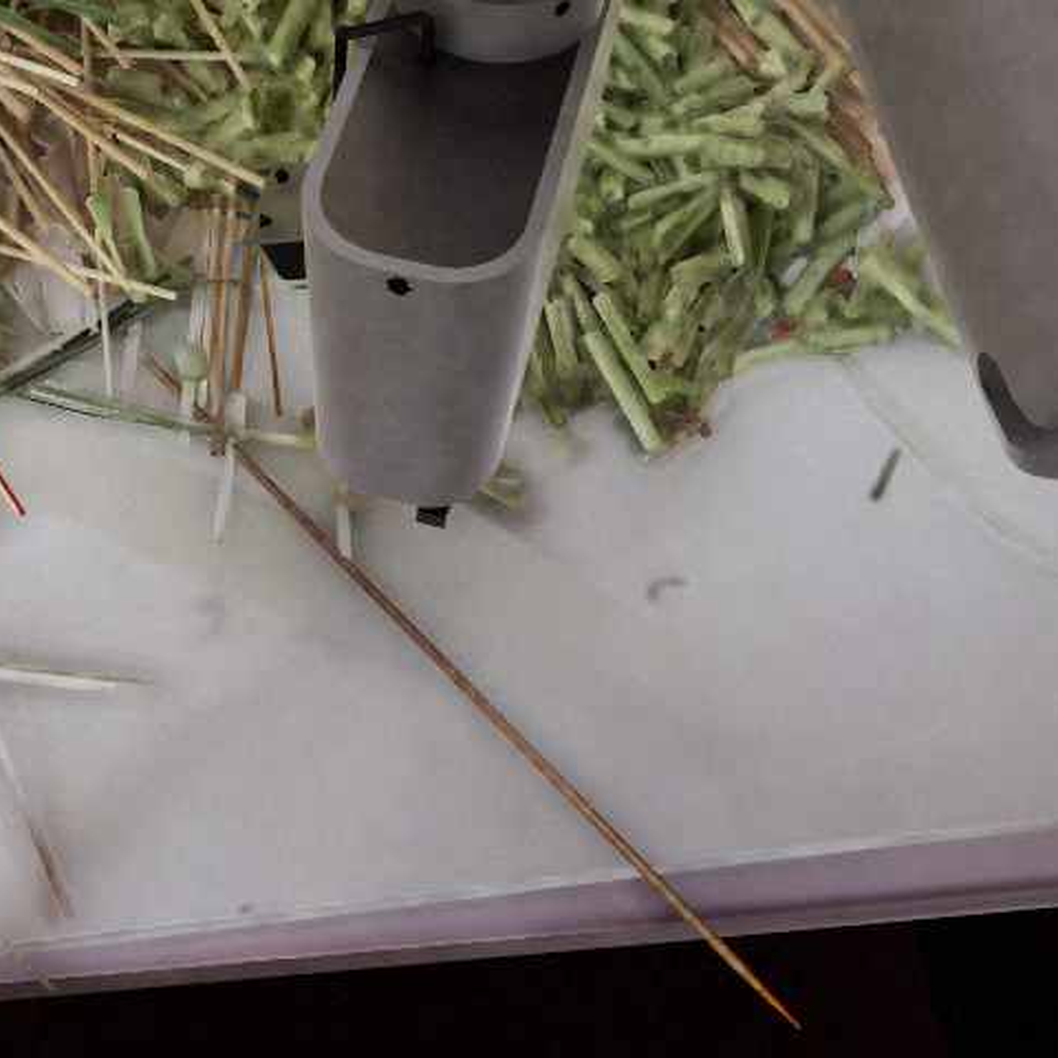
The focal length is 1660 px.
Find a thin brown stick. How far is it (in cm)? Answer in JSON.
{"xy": [294, 512], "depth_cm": 52.6}
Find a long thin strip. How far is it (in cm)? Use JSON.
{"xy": [60, 898], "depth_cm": 46.1}
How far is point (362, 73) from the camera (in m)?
0.342
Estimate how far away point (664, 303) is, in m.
0.556
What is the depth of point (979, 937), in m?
1.109
